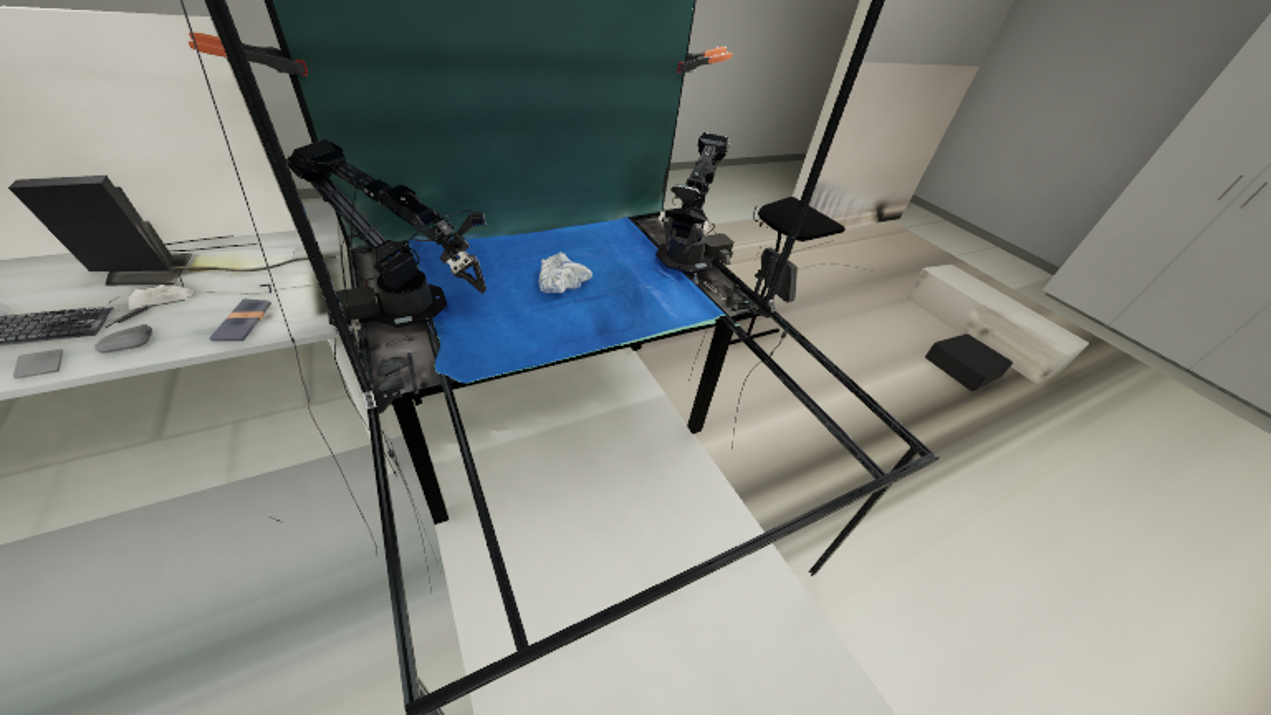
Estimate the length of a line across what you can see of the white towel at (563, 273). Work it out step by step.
True size ≈ 16.7 cm
Edges: (541, 273), (592, 273)
Size in pixels = 592 − 541 = 51 px
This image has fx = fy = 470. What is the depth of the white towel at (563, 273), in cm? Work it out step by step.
Distance from the camera = focal length × true size ÷ size in pixels = 470 × 16.7 ÷ 51 = 153.9 cm
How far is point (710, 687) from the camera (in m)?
1.385
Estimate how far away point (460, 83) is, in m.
1.400
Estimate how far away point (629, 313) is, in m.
1.482
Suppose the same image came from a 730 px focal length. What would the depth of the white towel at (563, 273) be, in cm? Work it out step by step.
Distance from the camera = focal length × true size ÷ size in pixels = 730 × 16.7 ÷ 51 = 239.0 cm
